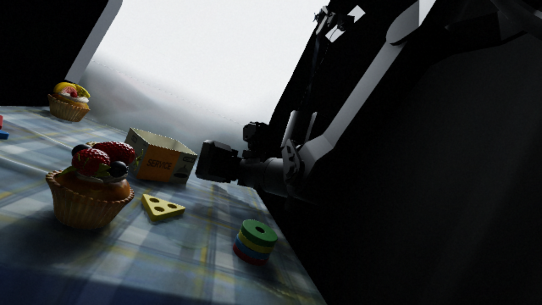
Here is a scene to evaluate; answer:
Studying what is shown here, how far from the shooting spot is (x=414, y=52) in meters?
0.229

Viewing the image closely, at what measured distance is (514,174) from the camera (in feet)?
1.403

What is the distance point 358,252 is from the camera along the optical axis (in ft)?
2.386

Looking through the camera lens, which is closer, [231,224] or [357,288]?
[231,224]

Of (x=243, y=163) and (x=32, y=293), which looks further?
(x=243, y=163)

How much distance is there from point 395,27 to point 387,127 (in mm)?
606

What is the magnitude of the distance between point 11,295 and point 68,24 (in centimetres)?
78.2

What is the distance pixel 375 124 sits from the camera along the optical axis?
0.260 metres

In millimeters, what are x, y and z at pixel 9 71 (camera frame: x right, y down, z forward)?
(-693, -215, 647)

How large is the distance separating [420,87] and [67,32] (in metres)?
1.029

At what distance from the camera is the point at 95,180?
204 mm

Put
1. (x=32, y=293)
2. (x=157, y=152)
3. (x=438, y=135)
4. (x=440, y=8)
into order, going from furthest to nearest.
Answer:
(x=440, y=8) > (x=438, y=135) > (x=157, y=152) > (x=32, y=293)

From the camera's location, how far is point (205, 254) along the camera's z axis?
0.251 metres

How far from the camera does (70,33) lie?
2.214ft

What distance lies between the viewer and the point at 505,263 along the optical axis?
40.6 centimetres

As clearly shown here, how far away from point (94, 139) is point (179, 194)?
22.6 centimetres

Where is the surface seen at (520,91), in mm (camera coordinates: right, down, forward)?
(496, -122, 485)
